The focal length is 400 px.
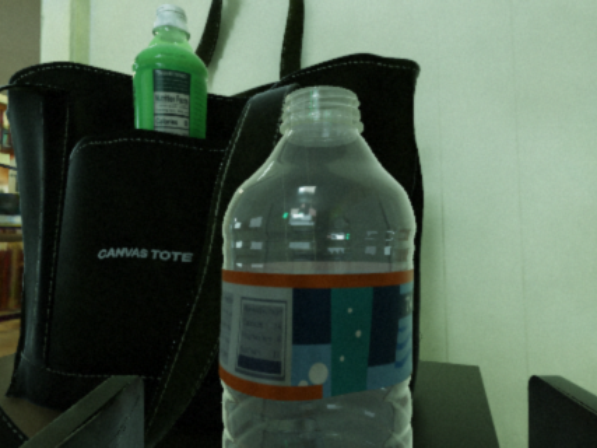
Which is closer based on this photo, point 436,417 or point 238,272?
point 238,272

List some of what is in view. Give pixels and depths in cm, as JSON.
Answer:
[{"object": "green bottle", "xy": [164, 83], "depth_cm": 32.6}, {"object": "clear plastic water bottle", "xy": [340, 207], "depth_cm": 10.9}]

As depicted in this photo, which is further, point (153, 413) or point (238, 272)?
point (153, 413)

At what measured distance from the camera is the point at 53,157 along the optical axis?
35.9cm

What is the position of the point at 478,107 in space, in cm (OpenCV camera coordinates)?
(22.1, -14.3, 48.8)

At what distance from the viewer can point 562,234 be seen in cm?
45.1

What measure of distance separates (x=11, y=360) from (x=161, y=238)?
32.6 cm

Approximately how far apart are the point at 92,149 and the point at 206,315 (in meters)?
0.190

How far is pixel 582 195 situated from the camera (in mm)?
446

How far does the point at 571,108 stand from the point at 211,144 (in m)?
0.407

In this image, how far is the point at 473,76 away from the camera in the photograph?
1.611ft

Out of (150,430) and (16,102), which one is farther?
(16,102)

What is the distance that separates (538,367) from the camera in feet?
1.493

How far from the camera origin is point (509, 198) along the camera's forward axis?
47.2cm

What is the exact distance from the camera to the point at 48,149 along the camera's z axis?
0.363m

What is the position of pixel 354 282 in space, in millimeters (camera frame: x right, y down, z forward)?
(15, 16, 109)

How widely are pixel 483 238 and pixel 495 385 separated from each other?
0.174m

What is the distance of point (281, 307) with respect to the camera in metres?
0.109
